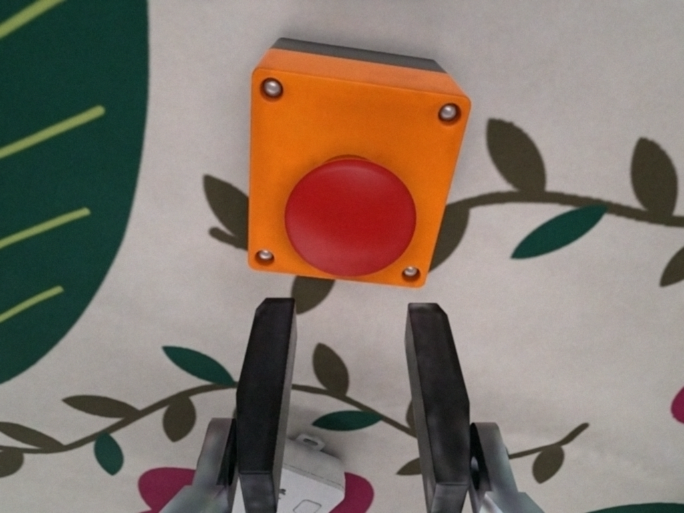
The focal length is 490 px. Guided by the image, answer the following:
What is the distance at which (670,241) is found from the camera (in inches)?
10.20

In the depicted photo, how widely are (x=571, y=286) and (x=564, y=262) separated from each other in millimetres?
18

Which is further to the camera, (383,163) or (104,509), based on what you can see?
(104,509)

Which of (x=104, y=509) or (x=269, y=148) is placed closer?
(x=269, y=148)

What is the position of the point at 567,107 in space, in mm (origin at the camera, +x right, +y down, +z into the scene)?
(102, -68, 223)

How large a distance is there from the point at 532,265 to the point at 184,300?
19.6 cm

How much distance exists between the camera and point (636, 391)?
0.32m

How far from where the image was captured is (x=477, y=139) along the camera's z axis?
0.748 feet

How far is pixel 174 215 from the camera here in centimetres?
25.2

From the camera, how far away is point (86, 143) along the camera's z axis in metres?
0.23

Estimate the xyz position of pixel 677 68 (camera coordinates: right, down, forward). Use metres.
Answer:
(0.146, -0.082, 0.213)

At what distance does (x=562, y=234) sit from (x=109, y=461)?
0.35 meters

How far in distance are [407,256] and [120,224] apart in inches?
6.12

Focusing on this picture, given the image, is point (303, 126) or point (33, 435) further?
point (33, 435)

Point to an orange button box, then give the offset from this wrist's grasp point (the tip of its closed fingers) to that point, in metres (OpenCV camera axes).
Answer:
(389, 172), offset (0.013, -0.042, 0.002)

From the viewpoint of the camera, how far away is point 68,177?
24.0 cm

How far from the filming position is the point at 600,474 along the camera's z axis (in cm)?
37.2

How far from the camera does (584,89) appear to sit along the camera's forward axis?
21.8 cm
